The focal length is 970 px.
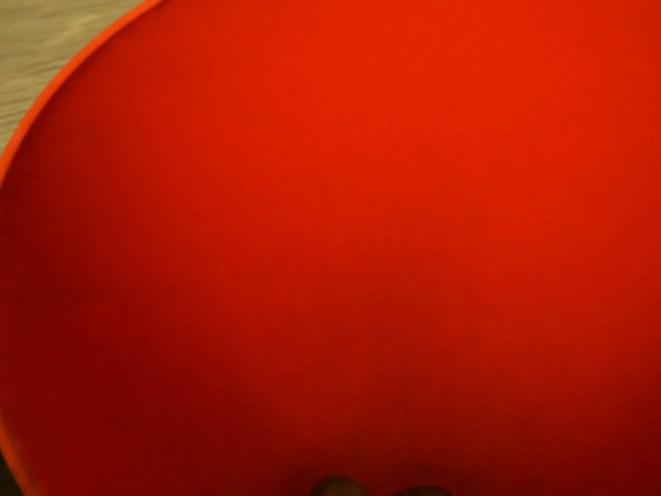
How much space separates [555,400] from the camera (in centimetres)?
15.4

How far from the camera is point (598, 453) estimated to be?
15.0 centimetres

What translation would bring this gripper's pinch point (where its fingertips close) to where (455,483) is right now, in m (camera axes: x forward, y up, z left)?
(0.074, -0.027, -0.014)

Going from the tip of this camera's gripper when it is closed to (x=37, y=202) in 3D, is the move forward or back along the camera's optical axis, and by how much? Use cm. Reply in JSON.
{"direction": "back", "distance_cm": 2.0}

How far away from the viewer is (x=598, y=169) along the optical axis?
122 mm

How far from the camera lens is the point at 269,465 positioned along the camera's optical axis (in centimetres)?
16.8

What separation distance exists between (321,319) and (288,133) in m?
0.039

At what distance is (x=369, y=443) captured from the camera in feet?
0.590

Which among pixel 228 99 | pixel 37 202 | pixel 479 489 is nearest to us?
pixel 37 202

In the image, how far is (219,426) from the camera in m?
0.149

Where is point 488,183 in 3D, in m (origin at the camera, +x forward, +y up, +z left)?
(0.132, 0.009, -0.021)

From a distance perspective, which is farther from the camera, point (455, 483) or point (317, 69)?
point (455, 483)

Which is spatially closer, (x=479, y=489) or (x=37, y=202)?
(x=37, y=202)

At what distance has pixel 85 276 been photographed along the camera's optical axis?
103mm

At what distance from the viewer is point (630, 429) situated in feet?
0.459

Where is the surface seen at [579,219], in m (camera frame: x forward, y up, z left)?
(0.129, 0.004, -0.033)

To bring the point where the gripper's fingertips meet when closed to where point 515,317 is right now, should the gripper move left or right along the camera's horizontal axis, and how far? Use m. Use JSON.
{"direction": "right", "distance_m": 0.019}

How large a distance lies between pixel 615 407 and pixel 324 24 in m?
0.072

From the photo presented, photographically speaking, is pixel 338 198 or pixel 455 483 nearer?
pixel 338 198

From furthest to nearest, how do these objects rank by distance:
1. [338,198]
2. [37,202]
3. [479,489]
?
[479,489] → [338,198] → [37,202]

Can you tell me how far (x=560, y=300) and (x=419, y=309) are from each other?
23 millimetres

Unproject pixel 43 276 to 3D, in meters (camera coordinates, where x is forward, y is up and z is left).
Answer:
(0.094, -0.003, 0.027)

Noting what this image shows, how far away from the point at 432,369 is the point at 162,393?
5.3 centimetres

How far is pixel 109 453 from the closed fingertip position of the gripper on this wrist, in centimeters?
3.5

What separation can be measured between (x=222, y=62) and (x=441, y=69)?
1.08 inches

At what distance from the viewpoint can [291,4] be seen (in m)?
0.108

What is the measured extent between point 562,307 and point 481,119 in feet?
0.110
